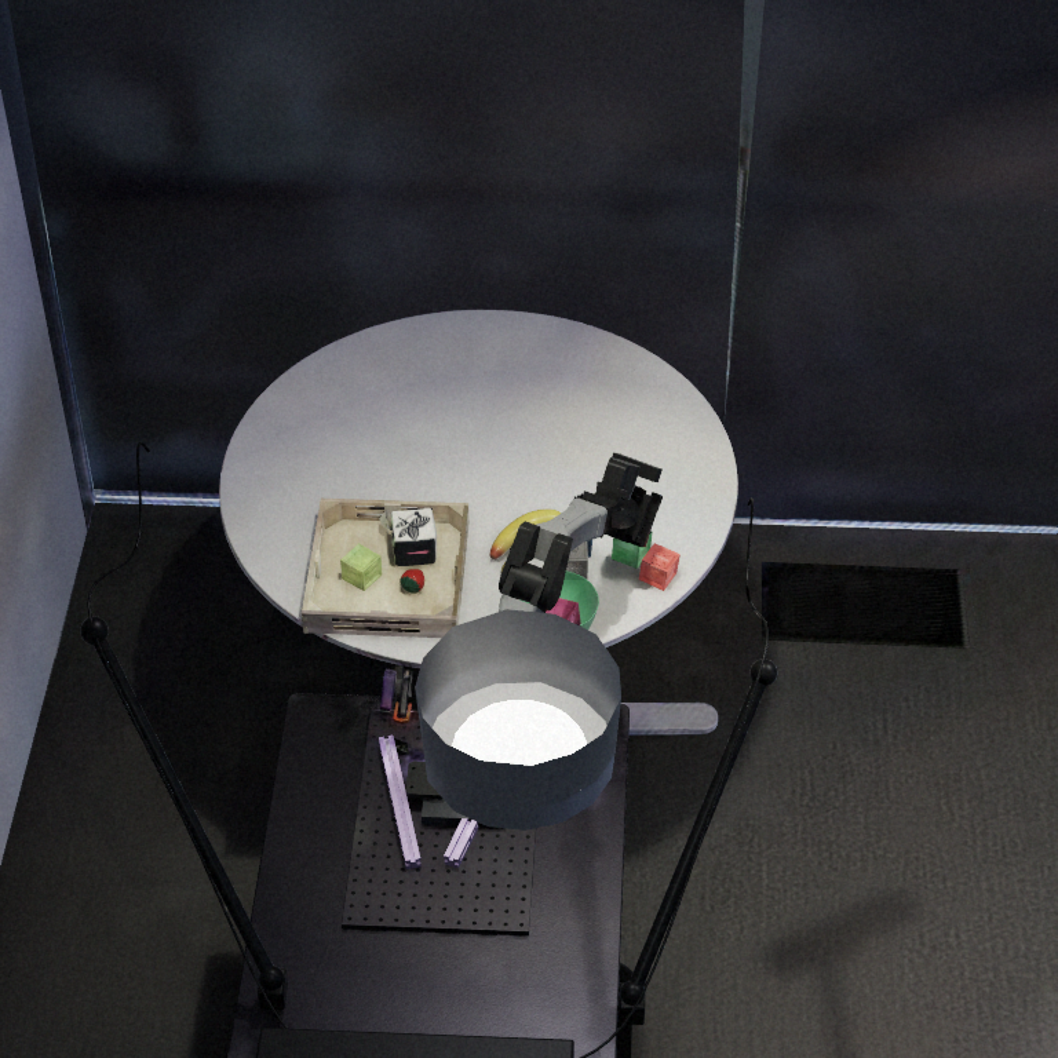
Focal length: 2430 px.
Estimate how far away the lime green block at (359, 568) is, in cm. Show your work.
True size ≈ 7.7 cm
Edge pixels: (347, 581), (375, 552)
Apparent size = √((375 - 347)² + (581 - 552)²) = 40 px
Depth = focal length × true size / apparent size = 2430 × 7.7 / 40 = 467.8 cm
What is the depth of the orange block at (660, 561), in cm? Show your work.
True size ≈ 7.5 cm
Edge pixels: (650, 585), (667, 548)
Apparent size = √((667 - 650)² + (585 - 548)²) = 41 px
Depth = focal length × true size / apparent size = 2430 × 7.5 / 41 = 444.5 cm
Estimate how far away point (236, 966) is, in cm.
479.6
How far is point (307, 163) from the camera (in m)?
5.01
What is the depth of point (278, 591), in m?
4.49
